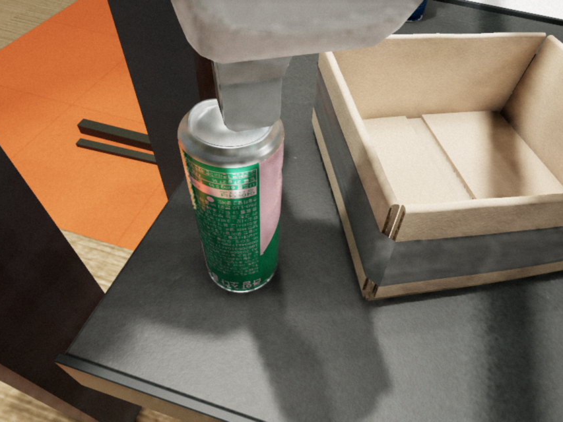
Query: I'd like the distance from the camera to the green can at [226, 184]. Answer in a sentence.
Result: Along the camera's viewing axis, the green can at [226, 184] is 7.3 inches out.
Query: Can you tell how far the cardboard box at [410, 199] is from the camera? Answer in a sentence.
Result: The estimated depth of the cardboard box at [410, 199] from the camera is 12.6 inches.
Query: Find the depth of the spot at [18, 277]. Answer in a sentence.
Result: The image puts the spot at [18, 277] at a depth of 16.9 inches.
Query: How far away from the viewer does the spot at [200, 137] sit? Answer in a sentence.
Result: The spot at [200, 137] lies at roughly 7.3 inches from the camera.
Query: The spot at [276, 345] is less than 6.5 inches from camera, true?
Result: No.
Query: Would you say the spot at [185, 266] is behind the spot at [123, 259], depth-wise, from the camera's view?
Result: No.
